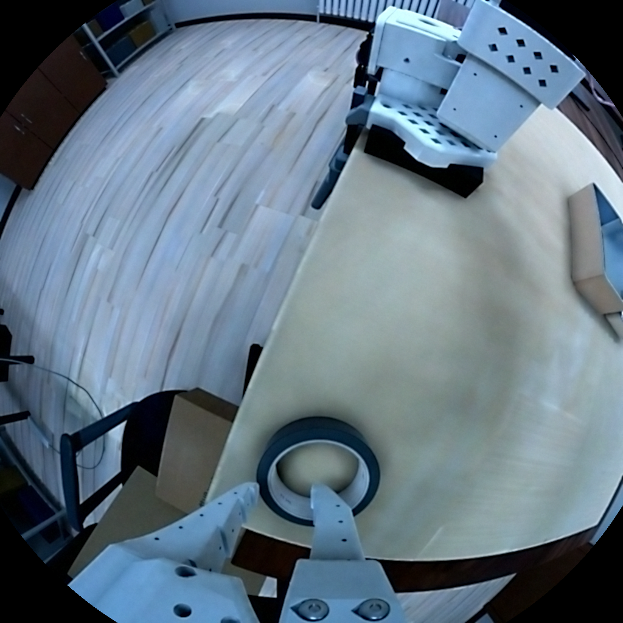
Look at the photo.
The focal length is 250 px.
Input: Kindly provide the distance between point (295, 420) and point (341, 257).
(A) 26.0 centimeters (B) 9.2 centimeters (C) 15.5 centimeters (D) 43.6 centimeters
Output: B
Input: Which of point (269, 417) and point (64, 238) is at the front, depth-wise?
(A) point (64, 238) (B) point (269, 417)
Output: B
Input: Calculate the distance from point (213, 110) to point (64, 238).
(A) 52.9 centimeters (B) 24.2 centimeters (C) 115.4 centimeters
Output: C
